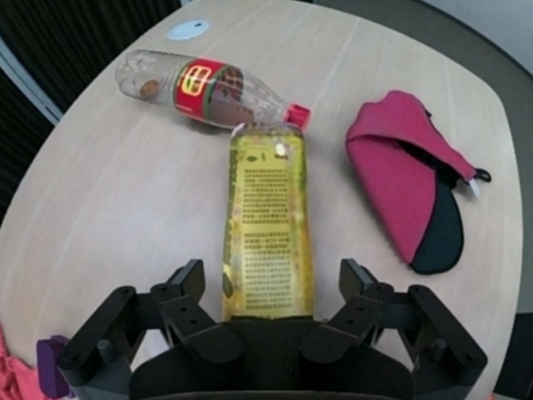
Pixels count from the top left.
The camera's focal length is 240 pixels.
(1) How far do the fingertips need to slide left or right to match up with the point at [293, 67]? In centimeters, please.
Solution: Right: 2.9 centimeters
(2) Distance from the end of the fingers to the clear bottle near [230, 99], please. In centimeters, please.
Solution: 14.4 centimeters
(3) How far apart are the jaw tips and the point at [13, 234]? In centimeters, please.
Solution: 36.6 centimeters
